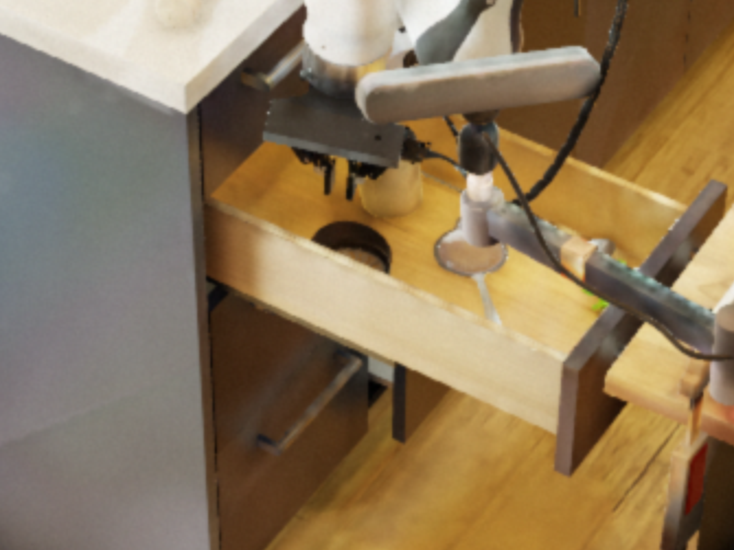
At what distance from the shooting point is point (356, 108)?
105.86 inches

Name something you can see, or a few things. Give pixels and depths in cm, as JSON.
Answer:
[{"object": "drawer", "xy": [261, 494], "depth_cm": 320.9}]

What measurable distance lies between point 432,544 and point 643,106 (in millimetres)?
756

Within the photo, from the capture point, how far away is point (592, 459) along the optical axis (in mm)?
3522

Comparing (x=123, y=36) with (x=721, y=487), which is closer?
(x=123, y=36)

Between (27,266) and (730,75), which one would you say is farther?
(730,75)

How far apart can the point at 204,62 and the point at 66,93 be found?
18.9cm

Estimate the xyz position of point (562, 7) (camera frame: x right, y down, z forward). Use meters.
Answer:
(0.232, -0.318, 3.301)

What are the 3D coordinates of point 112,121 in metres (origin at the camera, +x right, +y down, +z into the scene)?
(-0.253, -0.152, 2.761)

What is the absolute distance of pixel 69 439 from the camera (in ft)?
10.372

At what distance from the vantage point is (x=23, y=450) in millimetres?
3231

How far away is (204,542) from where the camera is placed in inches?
123.40

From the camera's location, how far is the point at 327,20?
2.624 meters

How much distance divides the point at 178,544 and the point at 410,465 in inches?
17.44

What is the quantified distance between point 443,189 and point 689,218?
31.1cm

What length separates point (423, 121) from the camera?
2.967 metres

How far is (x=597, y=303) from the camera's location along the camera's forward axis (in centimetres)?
283.9

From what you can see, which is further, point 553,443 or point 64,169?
point 553,443
